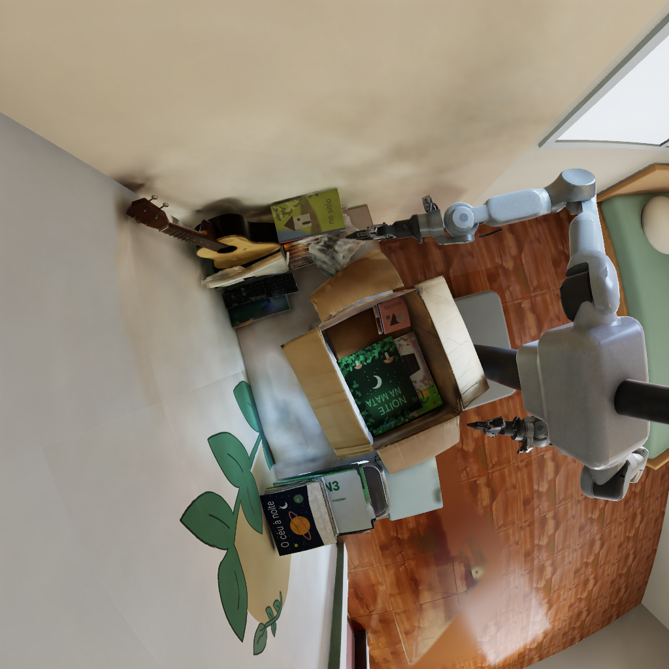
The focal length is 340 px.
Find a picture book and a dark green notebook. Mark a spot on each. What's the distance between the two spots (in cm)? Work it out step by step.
Picture book: at (409, 343), depth ≈ 113.3 cm
Dark green notebook: at (279, 303), depth ≈ 114.8 cm
Difference across the image ≈ 46.4 cm
Depth difference = 114.8 - 113.3 = 1.5 cm
Straight-line distance = √(difference across the image² + depth difference²) = √(46.4² + 1.5²) = 46.4 cm
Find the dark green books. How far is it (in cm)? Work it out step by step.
Location: (383, 366)
Edge pixels: (363, 348), (396, 419)
Size in pixels = √((396 - 363)² + (419 - 348)²) = 78 px
True size ≈ 27.2 cm
Depth = focal length × true size / size in pixels = 340 × 27.2 / 78 = 118.6 cm
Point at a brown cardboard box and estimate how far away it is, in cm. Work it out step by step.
Location: (461, 359)
Edge pixels: (307, 401), (464, 322)
Size in pixels = √((464 - 307)² + (401 - 322)²) = 176 px
True size ≈ 55.5 cm
Depth = focal length × true size / size in pixels = 340 × 55.5 / 176 = 107.2 cm
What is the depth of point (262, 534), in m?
0.89
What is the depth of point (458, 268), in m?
1.85
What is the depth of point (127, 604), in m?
0.31
